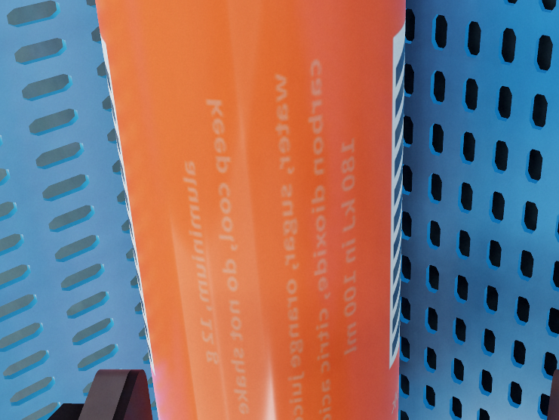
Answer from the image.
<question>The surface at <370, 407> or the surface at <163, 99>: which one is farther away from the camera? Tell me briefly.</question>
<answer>The surface at <370, 407>, it's more distant.</answer>
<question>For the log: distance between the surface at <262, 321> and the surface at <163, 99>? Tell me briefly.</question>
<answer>My estimate is 4.7 cm.</answer>
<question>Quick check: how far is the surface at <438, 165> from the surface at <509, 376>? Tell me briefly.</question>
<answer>Estimated: 5.4 cm.</answer>
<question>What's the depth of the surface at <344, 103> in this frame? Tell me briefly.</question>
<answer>Looks like 15.7 cm.</answer>
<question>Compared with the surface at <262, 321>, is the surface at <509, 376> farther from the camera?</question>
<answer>yes</answer>
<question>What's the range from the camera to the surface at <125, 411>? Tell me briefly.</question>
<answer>Somewhere near 13.9 cm.</answer>
